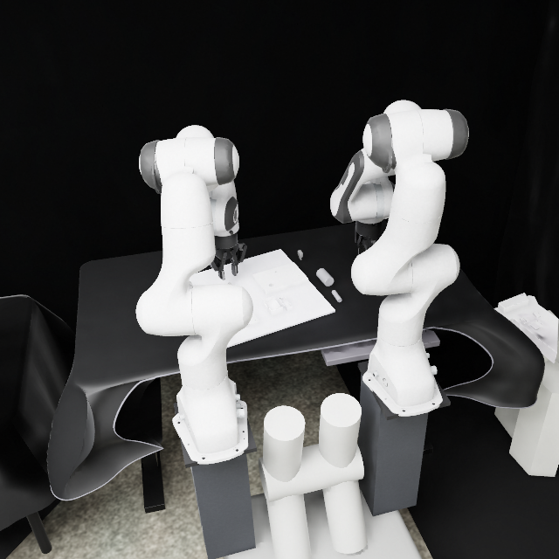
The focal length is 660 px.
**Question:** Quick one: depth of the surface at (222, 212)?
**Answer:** Its depth is about 1.80 m.

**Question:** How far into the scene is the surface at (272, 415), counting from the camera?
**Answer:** Estimated at 1.68 m.

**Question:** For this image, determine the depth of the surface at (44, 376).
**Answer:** The depth is 2.08 m.

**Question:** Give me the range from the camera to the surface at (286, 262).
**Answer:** 2.20 m or so.

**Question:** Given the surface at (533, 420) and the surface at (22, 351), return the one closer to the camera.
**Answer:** The surface at (22, 351), it seems.

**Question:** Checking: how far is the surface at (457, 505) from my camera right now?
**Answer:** The surface at (457, 505) sits about 2.28 m away.

